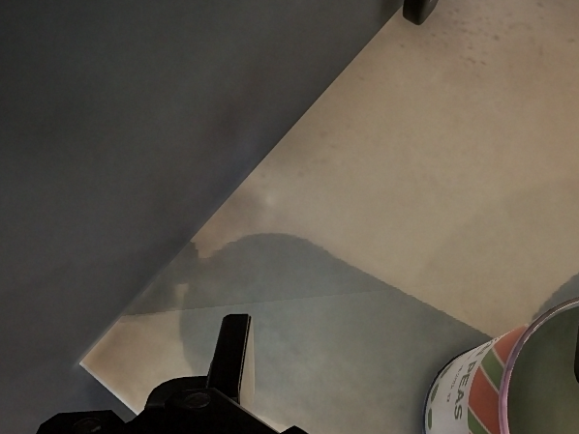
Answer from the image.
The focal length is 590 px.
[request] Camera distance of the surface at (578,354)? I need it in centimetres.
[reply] Roughly 15.5 cm.
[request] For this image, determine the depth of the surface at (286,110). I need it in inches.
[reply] 11.9 in or so.
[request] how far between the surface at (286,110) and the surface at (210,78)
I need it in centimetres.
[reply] The distance is about 9.0 cm.
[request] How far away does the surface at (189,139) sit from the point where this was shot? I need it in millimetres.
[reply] 234 mm from the camera.
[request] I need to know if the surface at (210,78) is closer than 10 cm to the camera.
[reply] No
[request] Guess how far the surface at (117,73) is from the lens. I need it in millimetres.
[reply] 171 mm.
